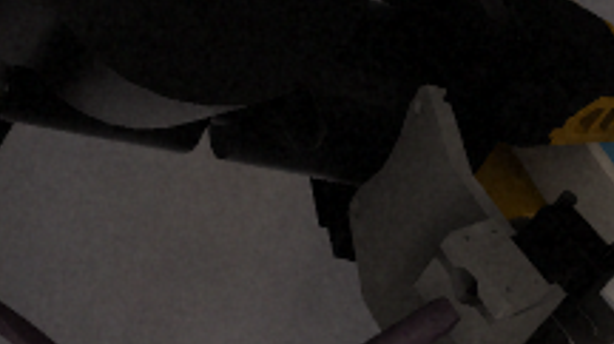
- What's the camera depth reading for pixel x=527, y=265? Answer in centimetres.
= 16.7
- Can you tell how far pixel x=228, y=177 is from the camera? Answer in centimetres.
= 44.3
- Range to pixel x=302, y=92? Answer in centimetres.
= 13.6
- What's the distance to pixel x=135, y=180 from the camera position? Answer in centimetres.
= 46.0
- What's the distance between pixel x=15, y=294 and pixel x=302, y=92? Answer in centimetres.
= 38.5
